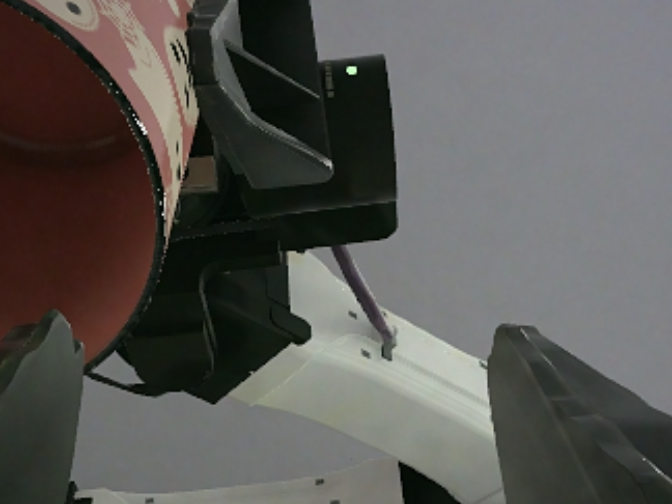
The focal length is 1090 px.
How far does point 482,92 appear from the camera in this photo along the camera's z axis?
2.911 ft

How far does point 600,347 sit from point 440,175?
21.9 cm

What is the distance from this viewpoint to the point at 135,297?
203 mm

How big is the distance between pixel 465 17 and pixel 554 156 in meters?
0.14

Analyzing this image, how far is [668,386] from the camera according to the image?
0.99m

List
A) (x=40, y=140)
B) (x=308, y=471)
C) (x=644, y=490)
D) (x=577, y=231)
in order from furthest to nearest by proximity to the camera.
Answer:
(x=308, y=471) → (x=577, y=231) → (x=40, y=140) → (x=644, y=490)

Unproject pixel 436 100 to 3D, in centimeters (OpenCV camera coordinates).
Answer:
(8.1, -12.2, 88.8)

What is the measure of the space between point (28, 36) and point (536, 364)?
0.674 feet

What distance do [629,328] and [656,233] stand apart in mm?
90

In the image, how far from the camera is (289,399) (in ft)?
1.62

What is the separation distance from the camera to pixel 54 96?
294mm

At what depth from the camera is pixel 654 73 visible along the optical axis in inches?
35.03

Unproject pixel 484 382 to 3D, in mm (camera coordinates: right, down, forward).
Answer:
(73, 65, 545)

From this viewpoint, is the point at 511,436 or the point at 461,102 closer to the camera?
the point at 511,436

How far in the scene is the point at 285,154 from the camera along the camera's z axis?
279mm

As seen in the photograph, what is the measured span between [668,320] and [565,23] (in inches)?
11.13

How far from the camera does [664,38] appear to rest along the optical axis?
0.88 meters

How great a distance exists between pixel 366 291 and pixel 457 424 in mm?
111

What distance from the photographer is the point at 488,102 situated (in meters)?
0.89

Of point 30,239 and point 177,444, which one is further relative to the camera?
point 177,444

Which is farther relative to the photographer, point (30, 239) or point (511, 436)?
point (30, 239)

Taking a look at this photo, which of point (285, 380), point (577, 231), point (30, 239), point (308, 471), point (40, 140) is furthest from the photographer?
point (308, 471)

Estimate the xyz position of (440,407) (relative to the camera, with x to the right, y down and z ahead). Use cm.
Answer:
(4.9, 7.3, 51.6)
